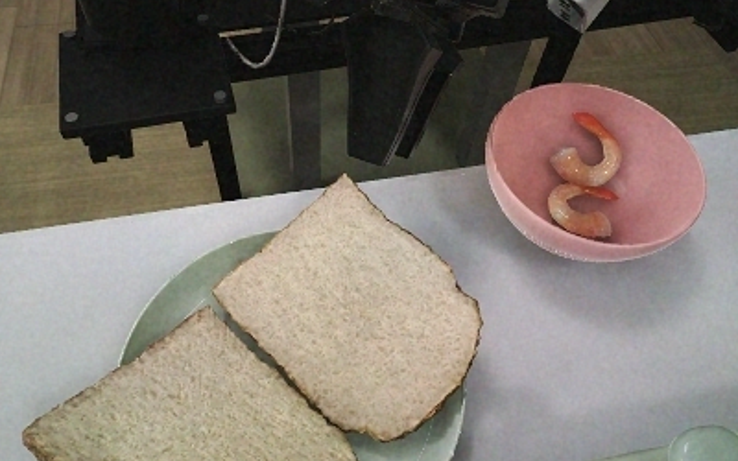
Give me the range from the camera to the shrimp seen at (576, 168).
About 40.0 centimeters.
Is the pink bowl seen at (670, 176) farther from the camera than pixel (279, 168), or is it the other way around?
Pixel (279, 168).
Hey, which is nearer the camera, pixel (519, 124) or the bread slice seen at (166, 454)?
The bread slice seen at (166, 454).
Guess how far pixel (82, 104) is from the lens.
About 42.9 centimeters.
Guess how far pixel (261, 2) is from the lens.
About 56.6 centimeters.
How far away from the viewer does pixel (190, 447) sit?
About 26.8 centimeters.
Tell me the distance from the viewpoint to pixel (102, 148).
About 43.9 centimeters.
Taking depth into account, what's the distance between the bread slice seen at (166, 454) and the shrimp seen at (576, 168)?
About 30.5 centimeters.
